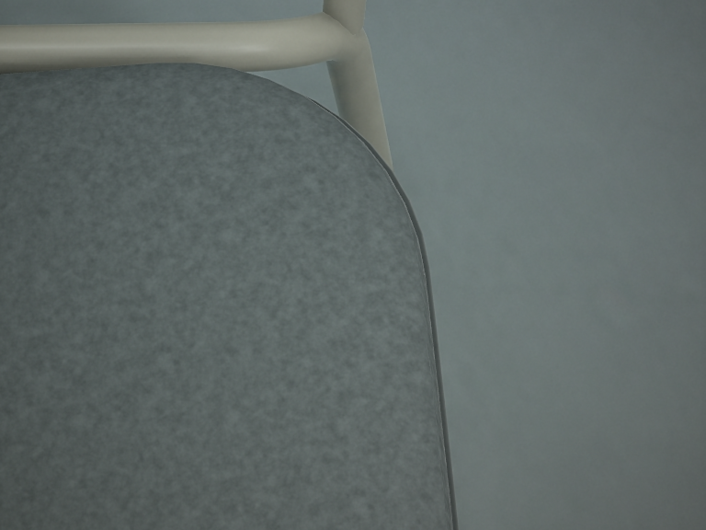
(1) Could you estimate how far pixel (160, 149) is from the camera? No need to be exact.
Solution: It's roughly 96 cm from the lens.
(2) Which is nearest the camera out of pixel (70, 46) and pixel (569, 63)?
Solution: Pixel (70, 46) is the nearer one.
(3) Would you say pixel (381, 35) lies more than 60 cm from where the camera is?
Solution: Yes
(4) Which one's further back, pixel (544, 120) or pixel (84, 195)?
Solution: Pixel (544, 120), I'd say.
